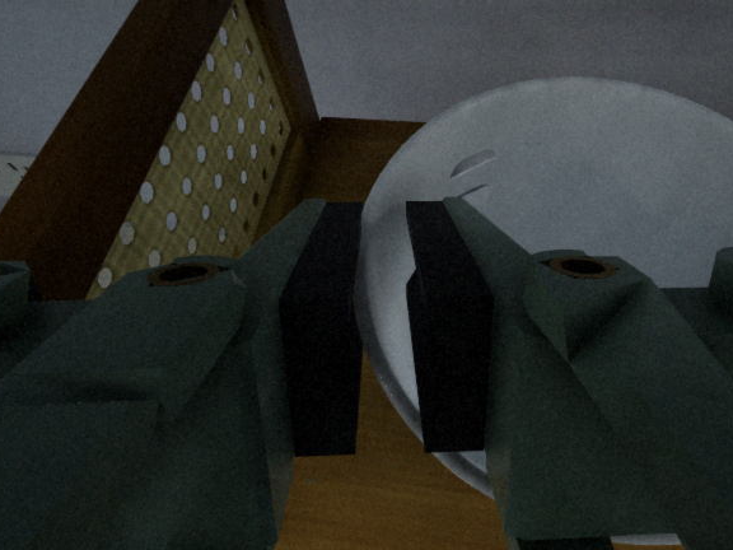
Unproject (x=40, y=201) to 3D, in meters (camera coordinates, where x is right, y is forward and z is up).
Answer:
(-0.066, 0.105, 0.015)

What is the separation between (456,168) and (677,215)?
55 mm

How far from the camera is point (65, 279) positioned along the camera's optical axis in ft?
0.351

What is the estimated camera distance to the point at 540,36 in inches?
11.26

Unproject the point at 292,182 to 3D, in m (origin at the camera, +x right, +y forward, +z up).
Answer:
(-0.033, 0.225, 0.042)

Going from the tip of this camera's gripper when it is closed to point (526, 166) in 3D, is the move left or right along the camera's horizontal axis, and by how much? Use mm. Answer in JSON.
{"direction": "right", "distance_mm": 36}

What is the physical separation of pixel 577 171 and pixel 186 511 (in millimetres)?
111

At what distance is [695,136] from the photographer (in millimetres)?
95

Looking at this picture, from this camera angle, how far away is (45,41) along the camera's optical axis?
0.371 meters

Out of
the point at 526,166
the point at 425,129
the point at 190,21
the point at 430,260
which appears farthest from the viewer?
the point at 190,21

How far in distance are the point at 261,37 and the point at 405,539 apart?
18.7 centimetres

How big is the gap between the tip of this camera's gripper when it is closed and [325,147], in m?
0.159

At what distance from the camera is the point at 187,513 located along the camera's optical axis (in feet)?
0.159

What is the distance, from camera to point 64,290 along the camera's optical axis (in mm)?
107

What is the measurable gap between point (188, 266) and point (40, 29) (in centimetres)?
41.6

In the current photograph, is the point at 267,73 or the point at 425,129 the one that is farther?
the point at 267,73

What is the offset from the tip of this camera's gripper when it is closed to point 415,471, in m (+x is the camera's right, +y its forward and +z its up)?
(0.013, 0.066, -0.072)

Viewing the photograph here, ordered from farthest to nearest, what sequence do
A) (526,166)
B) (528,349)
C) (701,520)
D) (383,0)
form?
(383,0) > (526,166) > (528,349) > (701,520)

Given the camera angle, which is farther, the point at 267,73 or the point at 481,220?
the point at 267,73

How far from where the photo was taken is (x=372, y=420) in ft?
0.582

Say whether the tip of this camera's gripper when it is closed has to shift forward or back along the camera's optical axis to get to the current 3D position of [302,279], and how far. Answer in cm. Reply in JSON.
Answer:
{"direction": "back", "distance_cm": 4.2}

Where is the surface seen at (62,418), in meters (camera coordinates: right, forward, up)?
(-0.015, 0.026, -0.007)

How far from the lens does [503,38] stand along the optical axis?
0.293 metres

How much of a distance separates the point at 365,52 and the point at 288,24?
0.425 feet

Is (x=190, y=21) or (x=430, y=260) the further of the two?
(x=190, y=21)

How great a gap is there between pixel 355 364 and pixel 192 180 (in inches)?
4.22

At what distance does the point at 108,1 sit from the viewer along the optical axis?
330 millimetres
